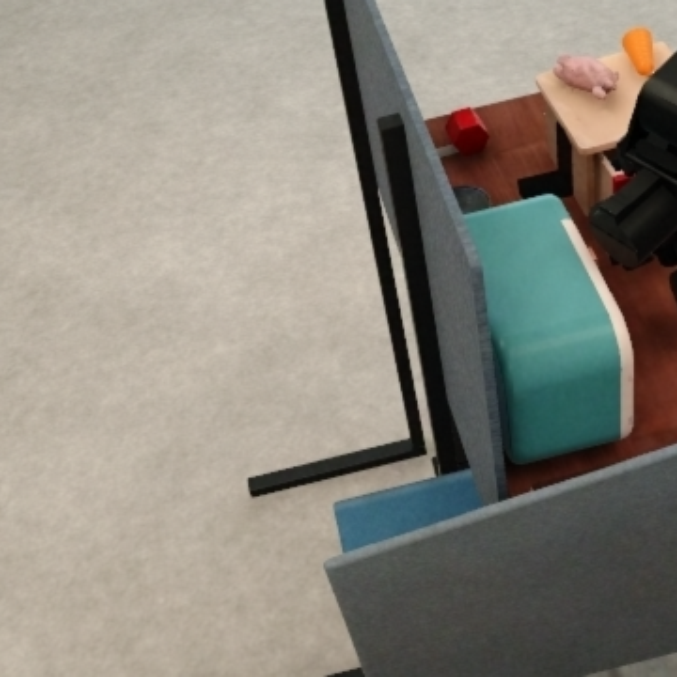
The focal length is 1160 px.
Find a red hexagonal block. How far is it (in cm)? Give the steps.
Position in the image: (459, 130)
Opposite edges: (456, 110), (477, 152)
Size in the image = √((477 − 456)² + (152 − 110)²) = 47 px
Actual size ≈ 5.4 cm
Distance = focal length × actual size / size in the image = 1160 × 5.4 / 47 = 133.3 cm
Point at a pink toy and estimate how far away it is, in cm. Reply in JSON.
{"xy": [583, 72], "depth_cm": 123.1}
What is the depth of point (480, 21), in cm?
287.5
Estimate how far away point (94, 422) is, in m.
2.116
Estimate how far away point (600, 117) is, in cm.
121.7
